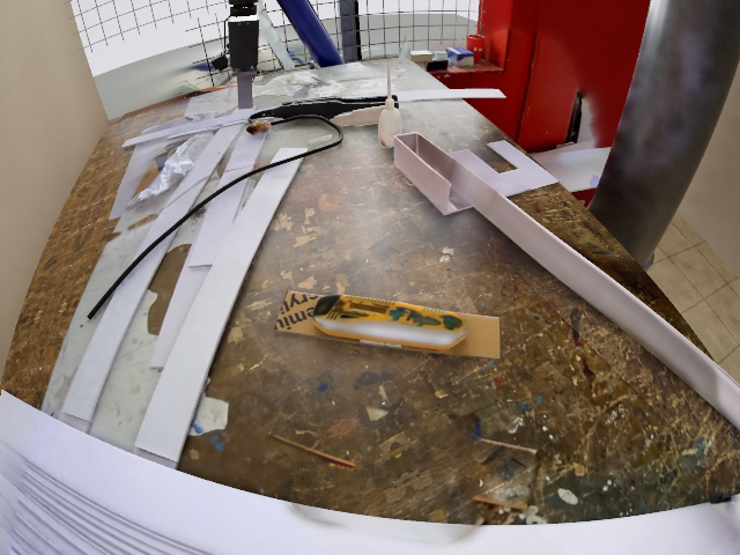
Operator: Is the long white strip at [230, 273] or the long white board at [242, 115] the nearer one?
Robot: the long white strip
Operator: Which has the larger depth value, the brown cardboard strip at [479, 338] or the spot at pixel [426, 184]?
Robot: the spot at pixel [426, 184]
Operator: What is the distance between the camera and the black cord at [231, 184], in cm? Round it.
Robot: 51 cm
